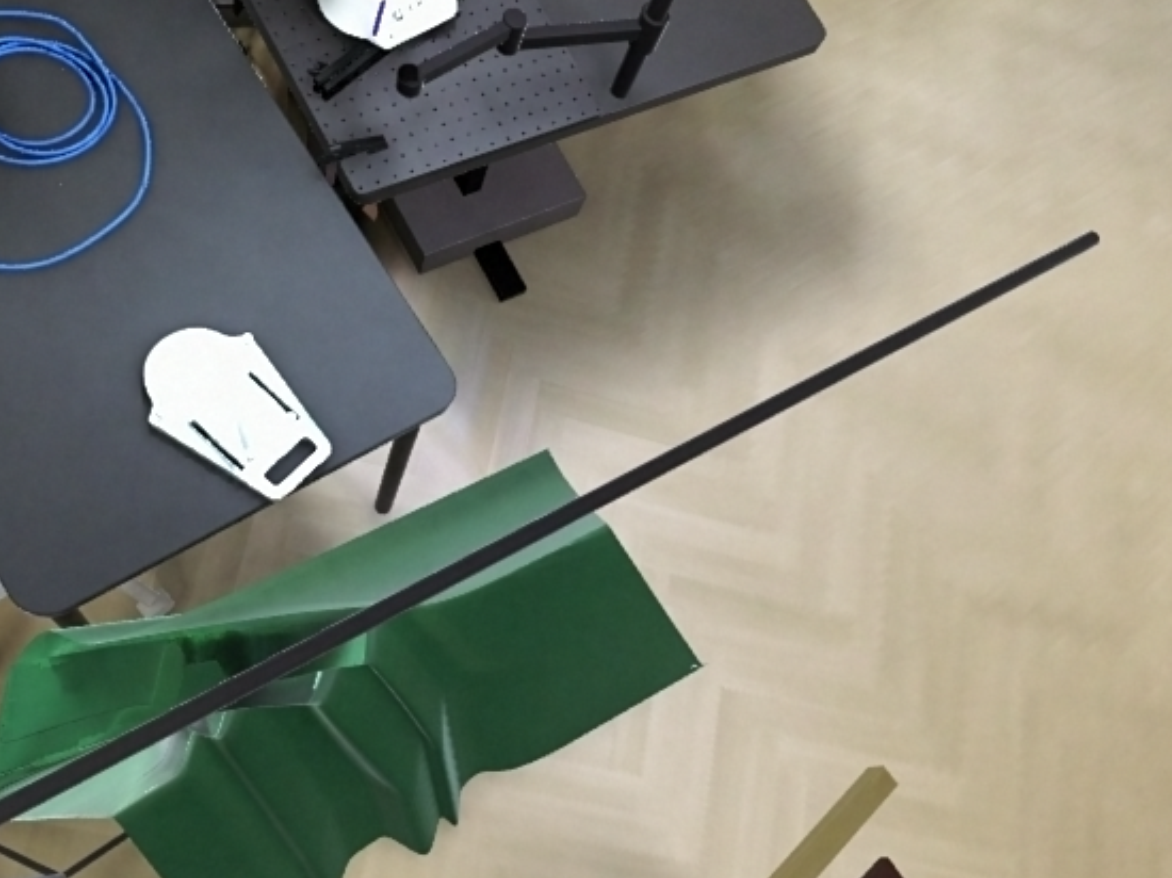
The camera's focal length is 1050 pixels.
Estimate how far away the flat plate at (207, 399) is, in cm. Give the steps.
Actual size ~ 28.2 cm
Edge pixels: (161, 341), (301, 481)
Apparent size = sqrt((301 - 161)**2 + (481 - 341)**2) = 198 px
Distance = focal length * actual size / apparent size = 1050 * 28.2 / 198 = 149.5 cm
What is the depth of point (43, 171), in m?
1.54
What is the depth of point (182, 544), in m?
1.44
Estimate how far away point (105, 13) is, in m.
1.64
